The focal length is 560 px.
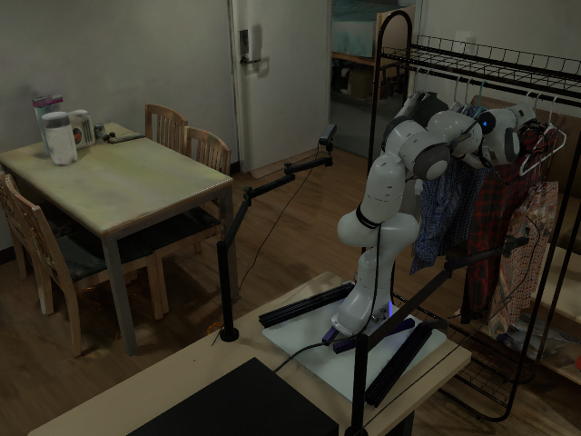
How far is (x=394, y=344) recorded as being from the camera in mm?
1869

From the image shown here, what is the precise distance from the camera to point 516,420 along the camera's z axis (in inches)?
99.53

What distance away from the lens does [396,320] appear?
1476 millimetres

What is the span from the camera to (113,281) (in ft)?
8.81

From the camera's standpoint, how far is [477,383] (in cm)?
271.9

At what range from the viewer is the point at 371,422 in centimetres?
160.0

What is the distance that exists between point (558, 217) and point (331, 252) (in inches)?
75.86

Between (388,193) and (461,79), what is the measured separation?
815 millimetres

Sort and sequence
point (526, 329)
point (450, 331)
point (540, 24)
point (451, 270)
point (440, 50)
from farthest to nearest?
point (540, 24) > point (450, 331) > point (526, 329) > point (440, 50) > point (451, 270)

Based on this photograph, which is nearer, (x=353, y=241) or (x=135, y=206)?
(x=353, y=241)

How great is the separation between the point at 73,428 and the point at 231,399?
0.46 m

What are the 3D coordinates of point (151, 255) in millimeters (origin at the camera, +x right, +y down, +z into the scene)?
(-736, 199, 2964)

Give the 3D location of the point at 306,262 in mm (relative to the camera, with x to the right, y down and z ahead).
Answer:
(103, 292, 3641)

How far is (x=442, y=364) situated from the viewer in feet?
5.91

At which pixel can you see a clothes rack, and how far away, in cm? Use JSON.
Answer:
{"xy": [445, 68], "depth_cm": 205.7}

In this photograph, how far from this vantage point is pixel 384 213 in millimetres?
1649

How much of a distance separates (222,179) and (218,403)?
5.216 feet

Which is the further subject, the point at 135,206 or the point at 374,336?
the point at 135,206
